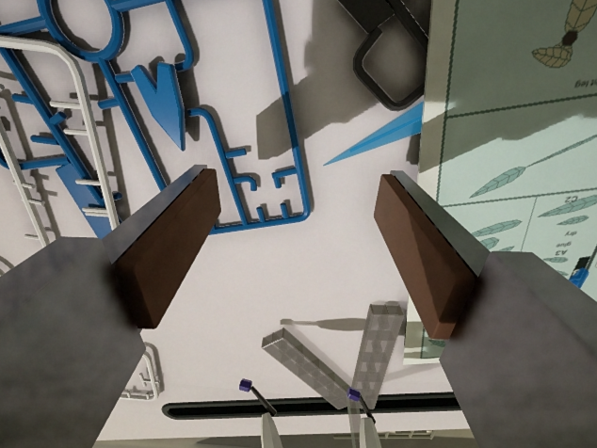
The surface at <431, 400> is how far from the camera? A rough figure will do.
Approx. 0.20 m.
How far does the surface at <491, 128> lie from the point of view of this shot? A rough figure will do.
Approx. 0.09 m.
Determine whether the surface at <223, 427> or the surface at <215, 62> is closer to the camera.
The surface at <215, 62>.
